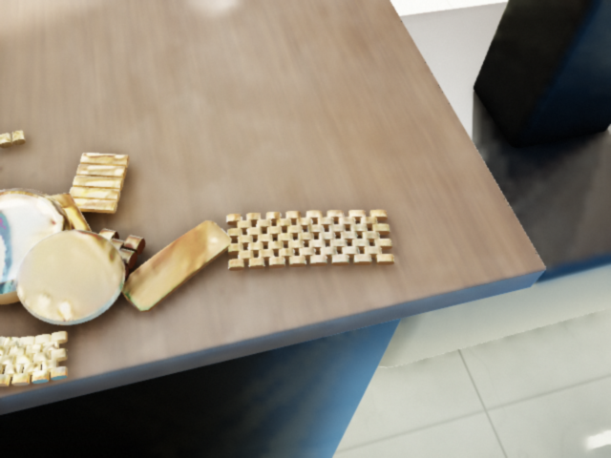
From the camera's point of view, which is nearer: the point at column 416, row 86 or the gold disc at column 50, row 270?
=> the gold disc at column 50, row 270
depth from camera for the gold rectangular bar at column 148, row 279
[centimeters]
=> 18.3cm
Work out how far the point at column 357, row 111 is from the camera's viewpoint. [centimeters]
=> 23.9cm
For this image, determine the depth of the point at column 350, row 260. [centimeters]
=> 19.7cm
